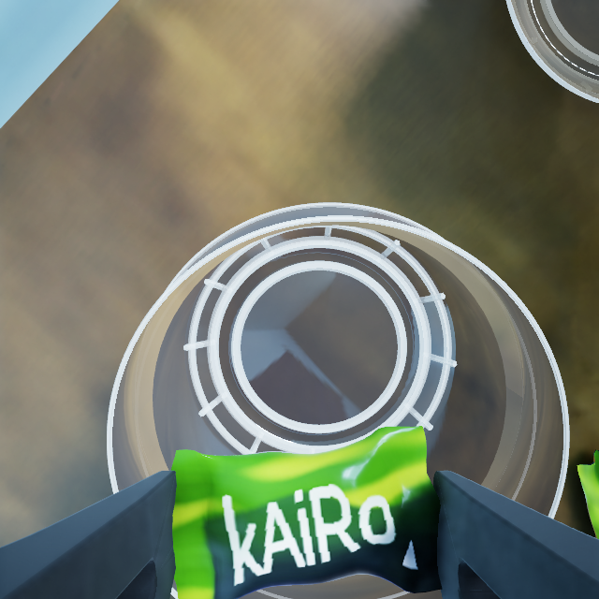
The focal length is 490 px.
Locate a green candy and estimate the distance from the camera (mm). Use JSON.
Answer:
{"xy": [384, 478], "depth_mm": 81}

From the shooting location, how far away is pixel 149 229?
0.168 m

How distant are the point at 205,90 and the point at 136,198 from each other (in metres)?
0.043

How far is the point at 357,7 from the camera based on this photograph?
0.525ft

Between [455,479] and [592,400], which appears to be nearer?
[455,479]

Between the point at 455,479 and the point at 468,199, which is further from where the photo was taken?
the point at 468,199

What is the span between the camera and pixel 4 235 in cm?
16.8

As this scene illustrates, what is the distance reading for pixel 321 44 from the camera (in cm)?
16.1

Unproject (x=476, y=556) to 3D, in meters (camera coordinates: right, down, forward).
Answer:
(0.023, 0.034, 0.064)

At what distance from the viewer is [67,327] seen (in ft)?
0.563

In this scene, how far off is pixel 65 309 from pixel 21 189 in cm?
4.3

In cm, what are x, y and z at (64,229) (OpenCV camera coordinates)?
(-8.1, -2.4, 16.8)

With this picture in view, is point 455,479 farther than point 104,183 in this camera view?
No

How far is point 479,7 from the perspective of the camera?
0.160 m

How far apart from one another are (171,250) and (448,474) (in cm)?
12.1

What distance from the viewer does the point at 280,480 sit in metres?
0.079

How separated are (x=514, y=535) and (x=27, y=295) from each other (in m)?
0.168

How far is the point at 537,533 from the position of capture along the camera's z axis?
5.2cm
